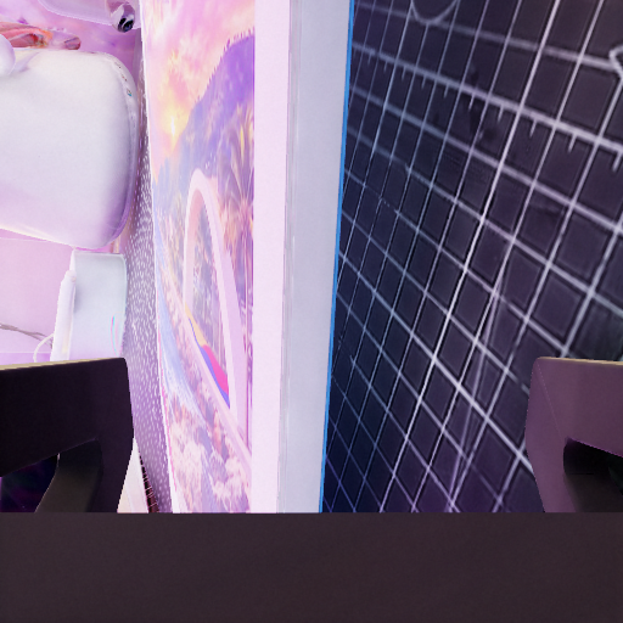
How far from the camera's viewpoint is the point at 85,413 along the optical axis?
80mm

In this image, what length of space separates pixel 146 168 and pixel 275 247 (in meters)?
0.400

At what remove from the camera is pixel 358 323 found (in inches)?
6.59

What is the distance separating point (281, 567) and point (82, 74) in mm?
545

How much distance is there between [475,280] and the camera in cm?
12.4

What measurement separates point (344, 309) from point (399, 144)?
0.148ft

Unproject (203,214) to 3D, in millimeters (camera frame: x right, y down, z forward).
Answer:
(-26, -24, 164)

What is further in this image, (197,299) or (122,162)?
(122,162)

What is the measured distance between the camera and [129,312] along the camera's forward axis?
0.537 metres

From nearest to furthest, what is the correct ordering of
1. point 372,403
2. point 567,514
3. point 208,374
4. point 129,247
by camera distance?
point 567,514 → point 372,403 → point 208,374 → point 129,247

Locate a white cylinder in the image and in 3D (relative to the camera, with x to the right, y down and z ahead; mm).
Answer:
(60,352), at (-208, 34, 556)

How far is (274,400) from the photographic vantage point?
132 mm

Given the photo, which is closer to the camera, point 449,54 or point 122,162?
point 449,54

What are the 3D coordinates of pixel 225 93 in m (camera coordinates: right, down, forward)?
(-0.017, -0.044, 0.134)

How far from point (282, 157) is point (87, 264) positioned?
0.476m

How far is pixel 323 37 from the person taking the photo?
104 millimetres

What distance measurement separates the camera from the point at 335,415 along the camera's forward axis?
0.582ft

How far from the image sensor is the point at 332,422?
17.8cm
